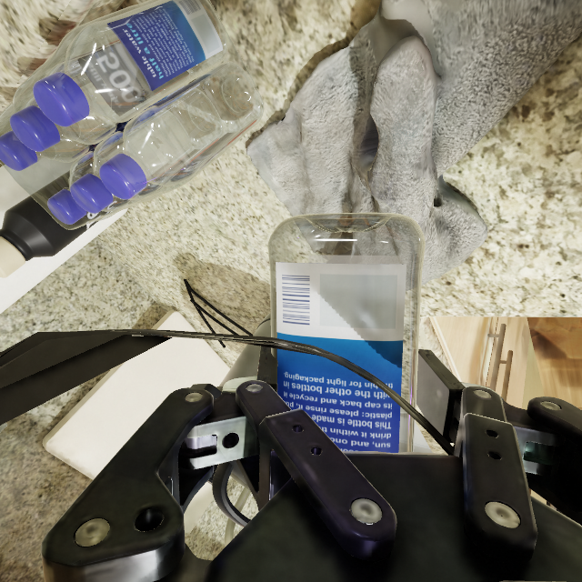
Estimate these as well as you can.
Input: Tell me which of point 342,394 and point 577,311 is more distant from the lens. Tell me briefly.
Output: Point 577,311 is the farther one.
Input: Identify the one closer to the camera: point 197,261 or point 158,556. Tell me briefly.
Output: Point 158,556 is closer to the camera.
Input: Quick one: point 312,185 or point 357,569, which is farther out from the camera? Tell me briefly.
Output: My answer is point 312,185.
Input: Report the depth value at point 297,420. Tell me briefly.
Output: Depth: 3.7 inches.
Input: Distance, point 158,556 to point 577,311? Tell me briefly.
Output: I'd say 17.9 inches.
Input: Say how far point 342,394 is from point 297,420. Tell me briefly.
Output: That's roughly 1.8 inches.
